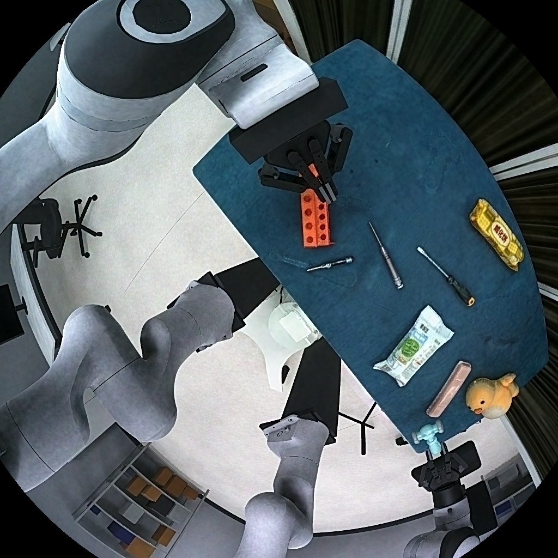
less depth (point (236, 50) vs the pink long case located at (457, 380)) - point (236, 50)
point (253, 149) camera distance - 5.9 inches
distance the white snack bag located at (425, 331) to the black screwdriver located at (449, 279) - 5.2 inches
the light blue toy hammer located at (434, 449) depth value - 13.9 inches
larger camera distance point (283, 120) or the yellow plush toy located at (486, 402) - the yellow plush toy located at (486, 402)
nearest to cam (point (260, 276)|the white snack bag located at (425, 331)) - the white snack bag located at (425, 331)
